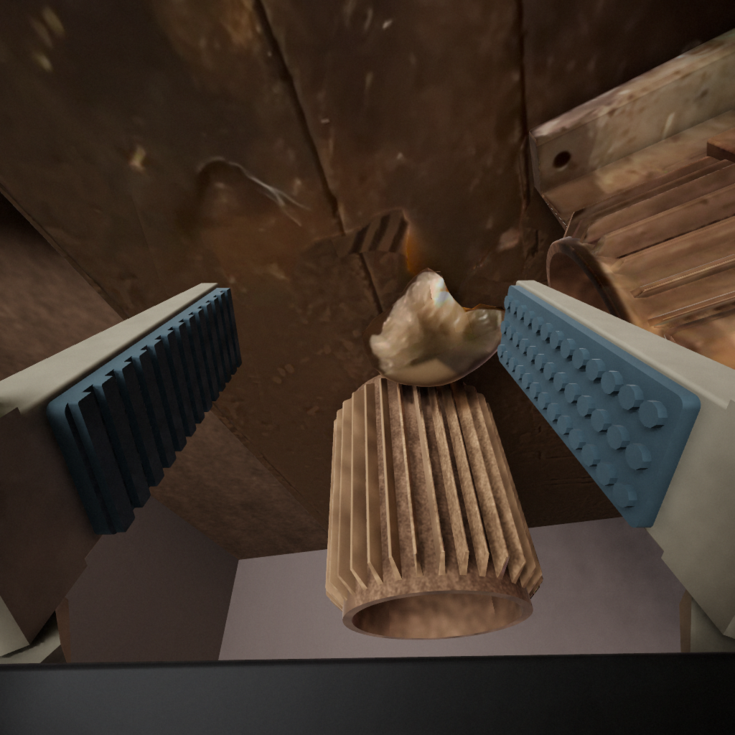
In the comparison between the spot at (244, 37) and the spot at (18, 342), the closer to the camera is the spot at (244, 37).
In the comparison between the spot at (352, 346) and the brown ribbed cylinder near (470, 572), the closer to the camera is the brown ribbed cylinder near (470, 572).
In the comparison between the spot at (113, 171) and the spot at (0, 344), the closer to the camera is the spot at (113, 171).
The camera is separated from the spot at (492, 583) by 25.5 centimetres.
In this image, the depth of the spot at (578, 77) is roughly 22.5 centimetres.
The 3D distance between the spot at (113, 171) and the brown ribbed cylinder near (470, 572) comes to 35.2 centimetres.
